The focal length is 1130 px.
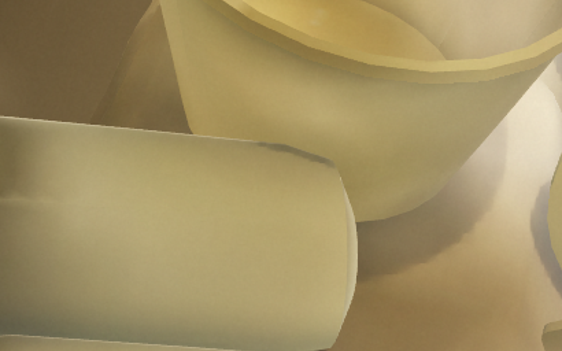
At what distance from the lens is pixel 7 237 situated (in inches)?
6.50

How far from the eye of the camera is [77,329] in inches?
6.77

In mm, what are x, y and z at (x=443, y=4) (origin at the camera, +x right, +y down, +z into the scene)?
(33, -35, 228)

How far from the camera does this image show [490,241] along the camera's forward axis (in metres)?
0.213

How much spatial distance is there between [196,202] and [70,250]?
0.74 inches

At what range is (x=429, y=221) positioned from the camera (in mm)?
214

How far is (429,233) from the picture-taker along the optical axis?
0.212 metres

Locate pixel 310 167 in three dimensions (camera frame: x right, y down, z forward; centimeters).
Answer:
(0.5, -0.1, 17.5)

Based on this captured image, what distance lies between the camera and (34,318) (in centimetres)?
17.0

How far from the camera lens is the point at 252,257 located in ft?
0.546

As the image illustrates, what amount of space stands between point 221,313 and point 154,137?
2.9cm

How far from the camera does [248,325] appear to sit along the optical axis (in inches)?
6.70

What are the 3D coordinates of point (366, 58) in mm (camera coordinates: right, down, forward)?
(12, -17, 160)

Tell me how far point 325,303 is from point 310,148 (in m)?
0.029

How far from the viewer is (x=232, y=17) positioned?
6.40 inches
